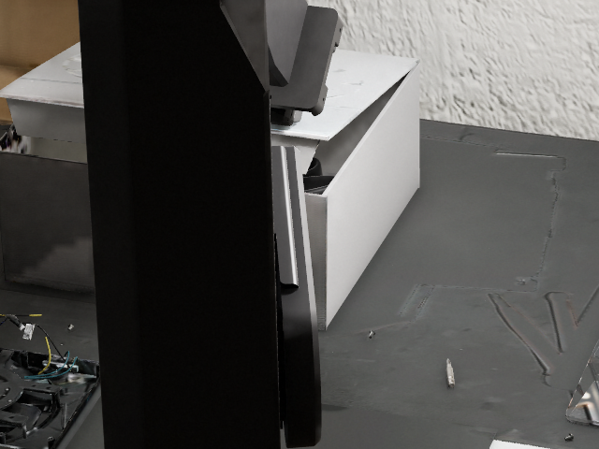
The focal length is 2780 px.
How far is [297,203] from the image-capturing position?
4.565ft

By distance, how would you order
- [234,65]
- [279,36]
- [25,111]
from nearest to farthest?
[234,65], [279,36], [25,111]

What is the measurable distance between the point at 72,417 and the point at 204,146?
1.501ft

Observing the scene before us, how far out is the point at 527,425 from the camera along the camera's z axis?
5.532ft

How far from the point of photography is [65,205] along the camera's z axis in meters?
1.81

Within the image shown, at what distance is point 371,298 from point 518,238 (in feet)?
0.42

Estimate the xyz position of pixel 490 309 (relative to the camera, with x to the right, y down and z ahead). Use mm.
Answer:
(124, 55, 1808)

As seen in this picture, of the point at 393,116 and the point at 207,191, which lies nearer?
the point at 207,191

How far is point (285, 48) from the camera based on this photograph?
5.306 ft

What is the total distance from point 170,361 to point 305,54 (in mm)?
396

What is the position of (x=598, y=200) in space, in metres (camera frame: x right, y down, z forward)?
(0.208, -0.017, 1.935)

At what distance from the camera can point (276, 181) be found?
4.592ft

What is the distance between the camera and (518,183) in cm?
195.9

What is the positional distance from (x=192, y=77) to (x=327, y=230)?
0.52 meters

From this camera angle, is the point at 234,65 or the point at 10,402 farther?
the point at 10,402

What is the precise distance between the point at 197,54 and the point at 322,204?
0.51 meters

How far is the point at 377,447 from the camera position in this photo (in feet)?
5.46

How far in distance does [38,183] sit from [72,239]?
0.143ft

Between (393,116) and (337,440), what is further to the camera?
(393,116)

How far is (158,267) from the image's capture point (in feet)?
4.21

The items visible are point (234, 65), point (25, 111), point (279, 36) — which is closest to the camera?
point (234, 65)

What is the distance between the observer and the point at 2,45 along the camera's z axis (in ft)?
6.98

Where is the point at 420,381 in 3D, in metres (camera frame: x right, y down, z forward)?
(0.075, 0.098, 1.733)
